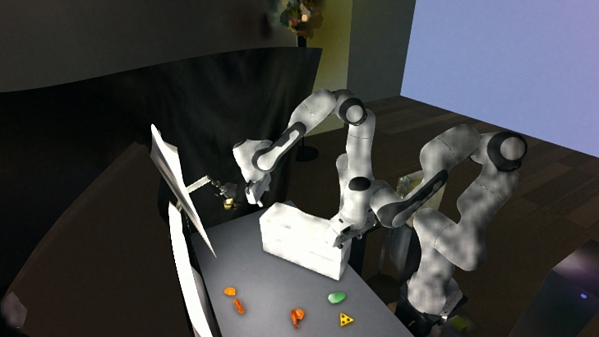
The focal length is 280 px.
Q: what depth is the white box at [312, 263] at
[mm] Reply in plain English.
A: The camera sees the white box at [312, 263] at a depth of 1245 millimetres.
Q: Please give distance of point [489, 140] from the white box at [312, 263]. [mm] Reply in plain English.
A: From point [489, 140] to the white box at [312, 263] it is 820 millimetres.
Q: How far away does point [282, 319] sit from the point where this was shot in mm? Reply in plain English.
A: Along the camera's viewing axis, point [282, 319] is 1072 millimetres out.
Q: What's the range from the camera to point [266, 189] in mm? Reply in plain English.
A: The camera sees point [266, 189] at a depth of 1349 millimetres.
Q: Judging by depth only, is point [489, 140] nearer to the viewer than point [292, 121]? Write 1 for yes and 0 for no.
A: 1
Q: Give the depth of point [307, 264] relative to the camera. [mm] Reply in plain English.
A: The distance from the camera to point [307, 264] is 1263 millimetres.
